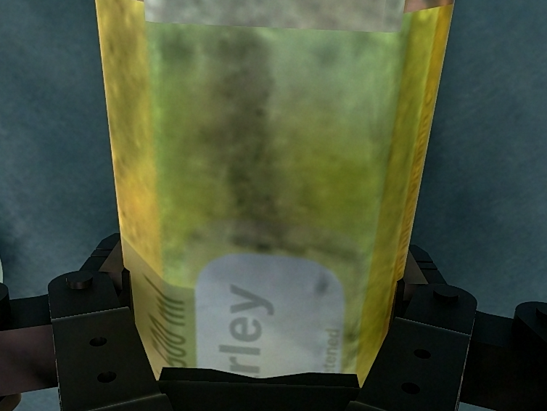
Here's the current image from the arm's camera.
1. Where along the depth axis is point column 5, row 112, counting from the camera, in mm? Tell me briefly.
157 mm or so.
2. Where along the depth axis is point column 169, row 159, counting from the camera, in mm? Tell me briefly.
95 mm or so.
3. Where along the depth axis is point column 62, row 221, counting from the camera, in mm? Tell me briefly.
174 mm or so.
4. Where along the depth axis is point column 196, row 127, counting from the camera, in mm? Tell me briefly.
92 mm or so.
